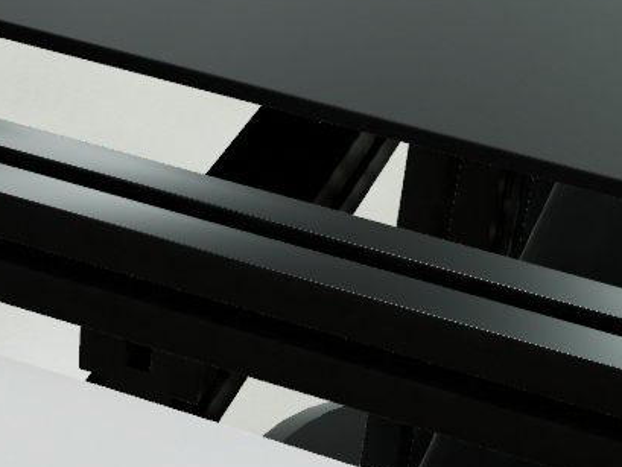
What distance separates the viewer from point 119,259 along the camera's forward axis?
1.299 feet

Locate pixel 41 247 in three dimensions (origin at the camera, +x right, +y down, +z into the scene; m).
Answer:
(-0.060, 0.003, 0.402)

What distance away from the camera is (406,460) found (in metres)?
0.846

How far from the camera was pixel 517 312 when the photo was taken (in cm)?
38.0

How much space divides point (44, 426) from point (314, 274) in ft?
0.521

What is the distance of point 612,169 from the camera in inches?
16.67

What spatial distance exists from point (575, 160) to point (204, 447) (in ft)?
0.704

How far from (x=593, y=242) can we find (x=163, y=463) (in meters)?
0.635

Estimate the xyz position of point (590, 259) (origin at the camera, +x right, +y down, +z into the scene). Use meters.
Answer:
(0.128, 0.012, 0.831)

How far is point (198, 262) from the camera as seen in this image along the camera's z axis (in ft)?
1.276

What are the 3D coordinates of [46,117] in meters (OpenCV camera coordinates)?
(-0.261, -0.114, 1.779)

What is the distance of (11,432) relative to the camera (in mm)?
228

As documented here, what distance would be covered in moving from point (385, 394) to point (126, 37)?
0.123 meters

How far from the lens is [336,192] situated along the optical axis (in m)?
0.488

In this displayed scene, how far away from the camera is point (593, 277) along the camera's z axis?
818 millimetres

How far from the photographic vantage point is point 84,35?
45.3cm

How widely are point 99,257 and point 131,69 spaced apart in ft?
0.227

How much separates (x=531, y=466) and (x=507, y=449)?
32.3 cm
